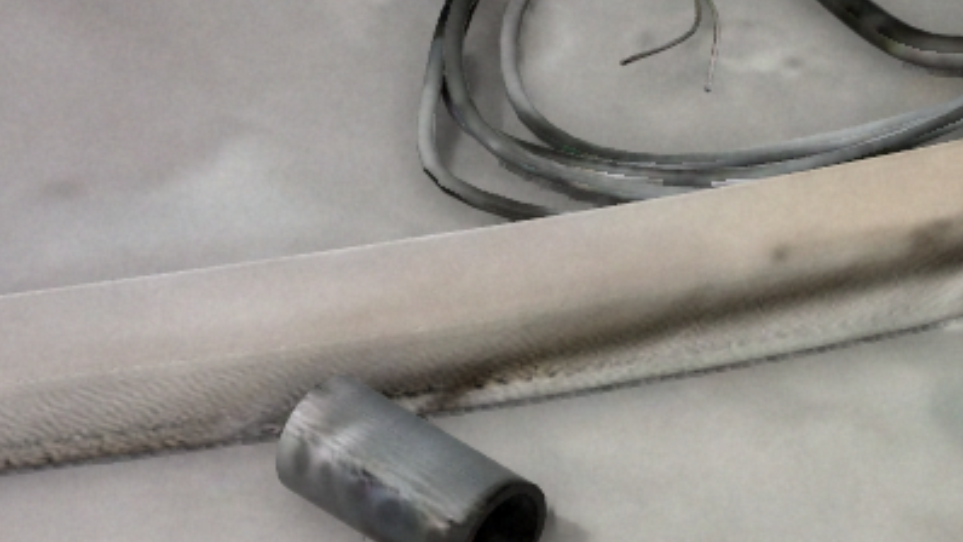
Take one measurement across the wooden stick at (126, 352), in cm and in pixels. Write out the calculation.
Physical span ≈ 4.4 cm
Edge pixels: (116, 280), (142, 451)
Span in pixels = √((142 - 116)² + (451 - 280)²) = 173 px
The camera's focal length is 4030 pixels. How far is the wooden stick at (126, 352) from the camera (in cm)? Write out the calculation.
Depth = focal length · physical span / span in pixels = 4030 · 4.4 / 173 = 102.5 cm
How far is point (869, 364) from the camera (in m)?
1.022
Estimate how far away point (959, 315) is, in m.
1.028
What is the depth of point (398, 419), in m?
0.977
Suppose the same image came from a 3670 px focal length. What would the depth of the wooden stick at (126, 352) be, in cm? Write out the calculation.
Depth = focal length · physical span / span in pixels = 3670 · 4.4 / 173 = 93.3 cm
